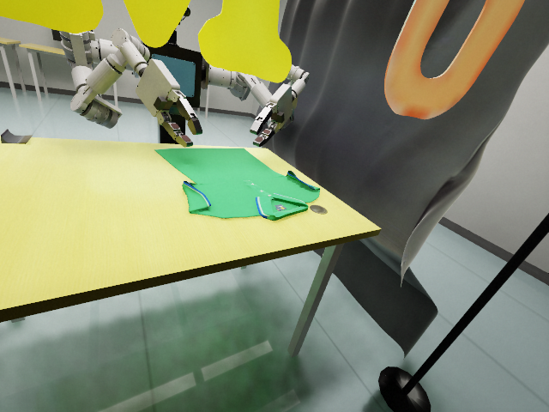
Camera distance of the point at (176,219), in cm?
Answer: 61.2 centimetres
For the point at (298,366) and the point at (3,209), whose distance to the camera is larger?
Answer: the point at (298,366)
What's the distance between the point at (393,291) and the green polo shirt @ (220,196), in cm?
Answer: 106.2 centimetres
Camera-to-green polo shirt @ (220,196) range, in cm?
Answer: 74.8 centimetres
Is the point at (376,51) more in the foreground than the point at (393,291)?
Answer: yes
I'm checking: the point at (320,406) further than 230 centimetres from the camera?
Answer: no
How far does the point at (297,77) lie from the point of view of this shot, in cm?
Answer: 120.1 centimetres
